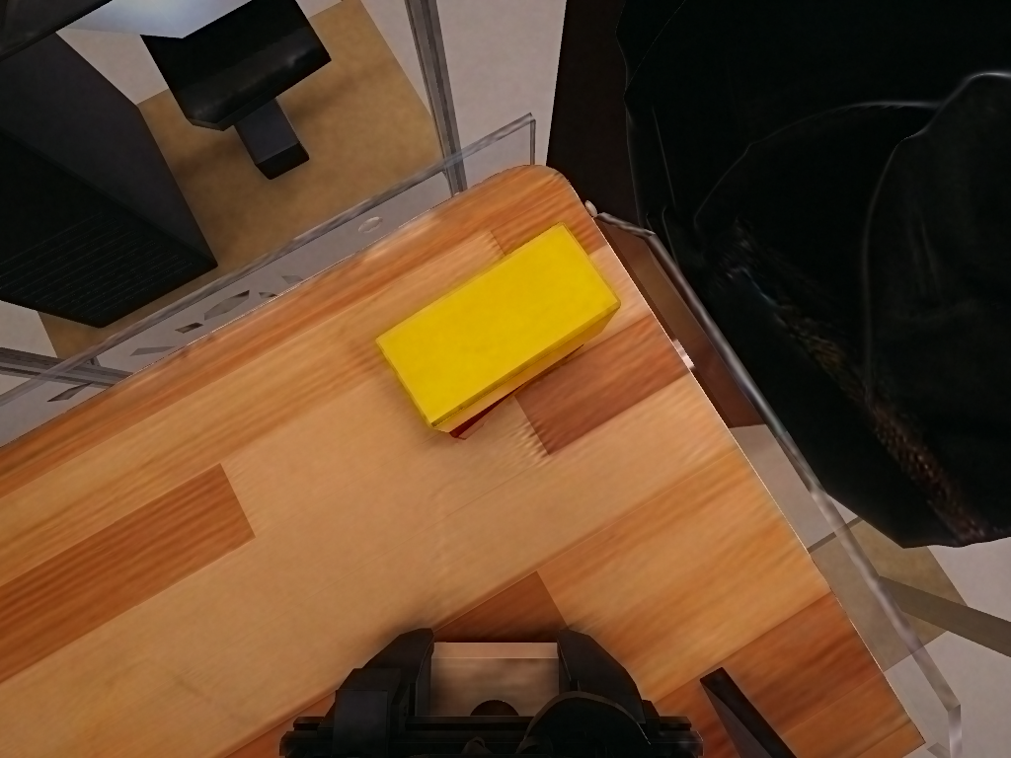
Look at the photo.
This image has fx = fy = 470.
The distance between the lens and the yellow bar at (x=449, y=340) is 5 inches.
